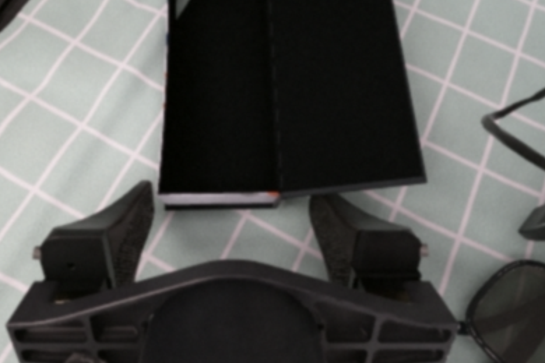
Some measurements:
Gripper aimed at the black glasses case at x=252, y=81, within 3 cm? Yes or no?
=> no
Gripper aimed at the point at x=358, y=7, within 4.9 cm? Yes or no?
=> no
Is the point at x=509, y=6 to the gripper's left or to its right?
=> right
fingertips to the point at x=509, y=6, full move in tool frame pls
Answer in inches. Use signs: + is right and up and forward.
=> (8.0, 3.7, 4.4)
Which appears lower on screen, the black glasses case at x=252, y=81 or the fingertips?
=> the fingertips
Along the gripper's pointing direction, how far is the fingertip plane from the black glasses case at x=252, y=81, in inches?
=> 2.4
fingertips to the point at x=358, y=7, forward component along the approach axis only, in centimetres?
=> 3.1
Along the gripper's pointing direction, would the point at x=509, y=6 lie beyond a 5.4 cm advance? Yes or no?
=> yes
